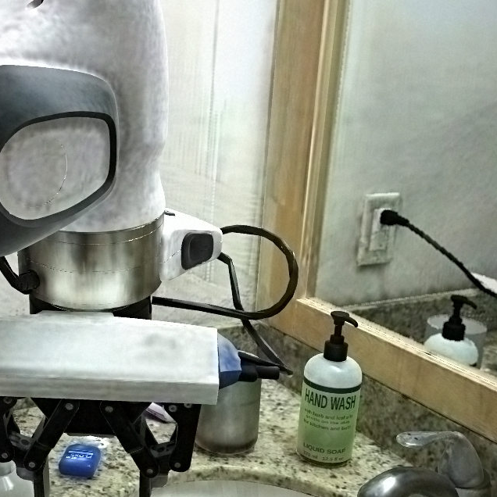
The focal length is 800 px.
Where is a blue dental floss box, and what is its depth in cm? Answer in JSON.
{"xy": [79, 459], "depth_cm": 92.0}
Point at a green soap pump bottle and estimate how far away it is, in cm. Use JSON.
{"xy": [316, 445], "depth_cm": 95.3}
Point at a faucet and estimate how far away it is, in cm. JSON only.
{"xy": [467, 473], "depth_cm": 81.0}
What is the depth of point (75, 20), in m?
0.375
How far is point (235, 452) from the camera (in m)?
0.972
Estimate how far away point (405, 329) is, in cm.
97.6
